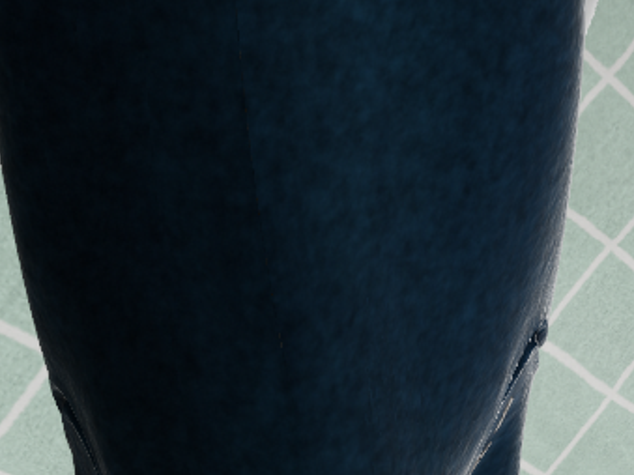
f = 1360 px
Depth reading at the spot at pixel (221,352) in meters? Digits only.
0.157
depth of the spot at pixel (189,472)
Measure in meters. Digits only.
0.161
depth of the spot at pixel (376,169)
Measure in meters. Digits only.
0.163
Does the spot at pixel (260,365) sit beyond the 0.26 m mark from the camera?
No
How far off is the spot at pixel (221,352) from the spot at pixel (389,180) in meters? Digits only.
0.029
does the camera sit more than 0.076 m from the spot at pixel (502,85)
Yes
